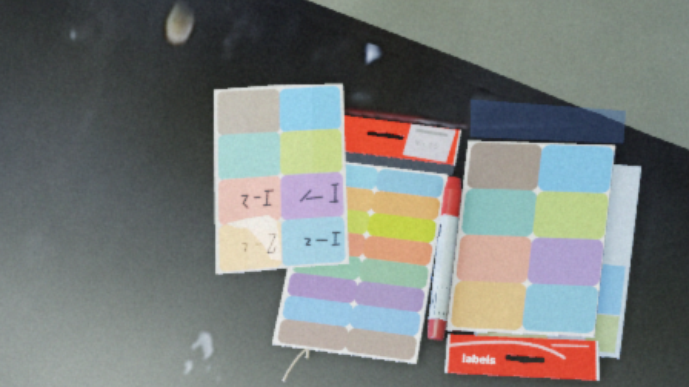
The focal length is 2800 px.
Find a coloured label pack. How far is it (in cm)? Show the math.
Location: (522, 258)
Edges: (520, 333), (541, 143)
Apparent span = sqrt((541 - 520)**2 + (333 - 143)**2) = 191 px
Actual span ~ 17.4 cm
Distance = focal length * actual span / apparent span = 2800 * 17.4 / 191 = 255.1 cm
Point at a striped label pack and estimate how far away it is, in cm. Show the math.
Location: (372, 300)
Edges: (344, 354), (389, 121)
Apparent span = sqrt((389 - 344)**2 + (354 - 121)**2) = 237 px
Actual span ~ 21.9 cm
Distance = focal length * actual span / apparent span = 2800 * 21.9 / 237 = 258.7 cm
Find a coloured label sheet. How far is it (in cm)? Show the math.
Location: (283, 218)
Edges: (276, 86), (282, 268)
Apparent span = sqrt((282 - 276)**2 + (268 - 86)**2) = 182 px
Actual span ~ 17.4 cm
Distance = focal length * actual span / apparent span = 2800 * 17.4 / 182 = 267.7 cm
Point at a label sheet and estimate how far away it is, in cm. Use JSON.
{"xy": [611, 320], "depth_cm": 246.0}
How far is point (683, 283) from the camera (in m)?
2.454
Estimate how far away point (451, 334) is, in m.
2.495
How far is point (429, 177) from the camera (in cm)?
253.0
